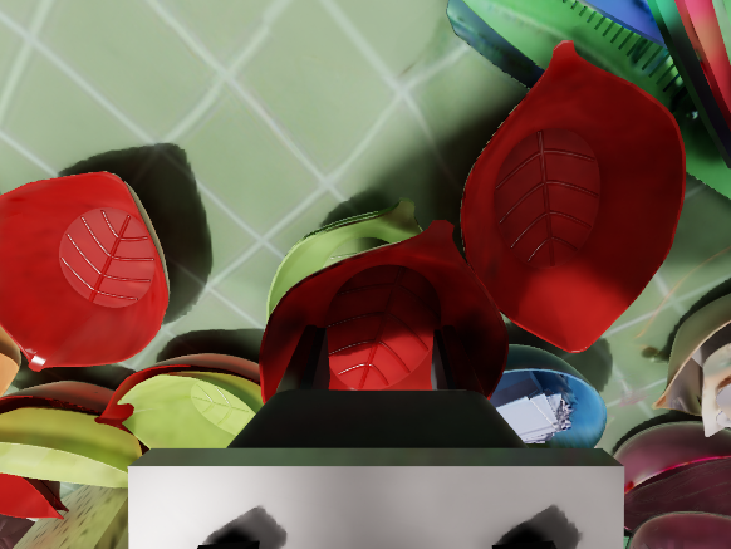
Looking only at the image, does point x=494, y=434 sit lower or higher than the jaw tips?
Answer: In the image, point x=494, y=434 appears lower than the jaw tips.
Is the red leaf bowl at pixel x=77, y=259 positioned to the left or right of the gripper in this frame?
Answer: Left, judging by the image.
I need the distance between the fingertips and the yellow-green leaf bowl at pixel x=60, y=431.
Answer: About 17.6cm from the yellow-green leaf bowl at pixel x=60, y=431.
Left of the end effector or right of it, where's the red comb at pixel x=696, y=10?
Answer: Right, that's it.
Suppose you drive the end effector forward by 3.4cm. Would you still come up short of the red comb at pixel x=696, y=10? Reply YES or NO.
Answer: NO
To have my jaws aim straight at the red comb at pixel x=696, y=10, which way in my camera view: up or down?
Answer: Shift up, then it points at the red comb at pixel x=696, y=10.
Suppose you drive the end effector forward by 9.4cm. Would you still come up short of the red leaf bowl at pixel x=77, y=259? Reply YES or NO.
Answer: NO
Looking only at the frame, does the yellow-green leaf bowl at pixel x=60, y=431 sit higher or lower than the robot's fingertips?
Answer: The yellow-green leaf bowl at pixel x=60, y=431 is lower in the frame.
